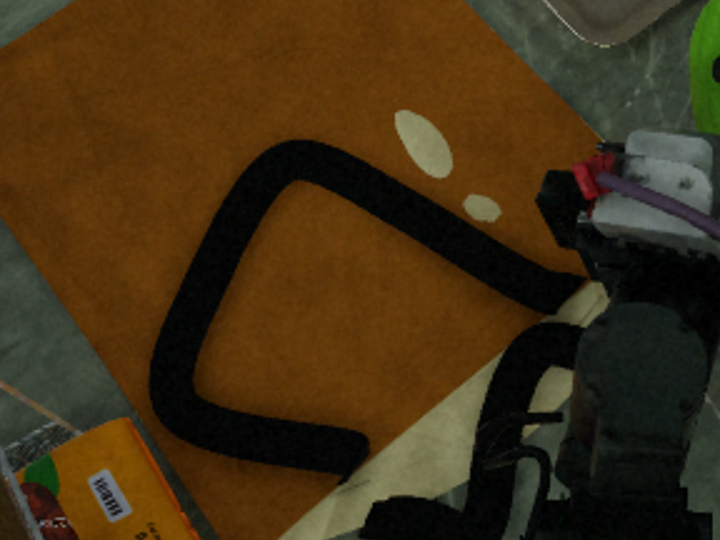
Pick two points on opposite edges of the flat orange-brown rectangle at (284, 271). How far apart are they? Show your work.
True size ≈ 34.4 cm
Edge pixels: (120, 384), (552, 88)
Size in the image = √((552 - 120)² + (384 - 88)²) = 524 px
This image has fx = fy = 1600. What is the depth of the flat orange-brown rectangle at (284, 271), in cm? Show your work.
Distance = focal length × true size / size in the image = 1600 × 34.4 / 524 = 105.0 cm
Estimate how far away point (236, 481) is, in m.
0.987
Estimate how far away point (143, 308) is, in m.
1.034
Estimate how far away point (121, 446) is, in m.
0.934
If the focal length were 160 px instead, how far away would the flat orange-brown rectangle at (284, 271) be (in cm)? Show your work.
Distance = focal length × true size / size in the image = 160 × 34.4 / 524 = 10.5 cm
